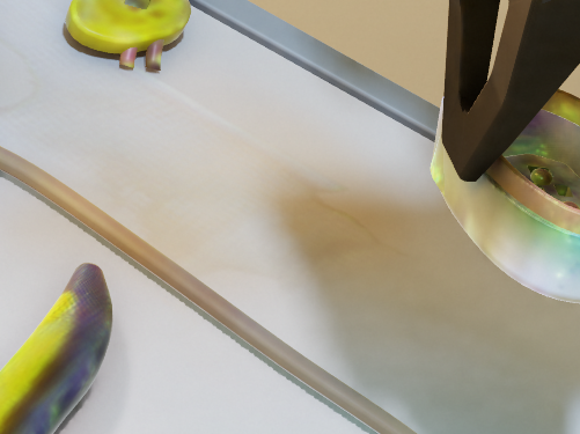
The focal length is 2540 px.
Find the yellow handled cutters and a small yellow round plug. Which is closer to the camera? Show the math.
Yellow handled cutters: pixel (42, 381), depth: about 54.6 cm
Small yellow round plug: pixel (112, 0), depth: about 67.3 cm
Compare the depths: 54.6 < 67.3
Closer: yellow handled cutters
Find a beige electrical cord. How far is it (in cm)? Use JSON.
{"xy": [29, 177], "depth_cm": 61.2}
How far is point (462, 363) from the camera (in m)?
0.618
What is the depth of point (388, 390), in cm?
60.1
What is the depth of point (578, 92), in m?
2.177
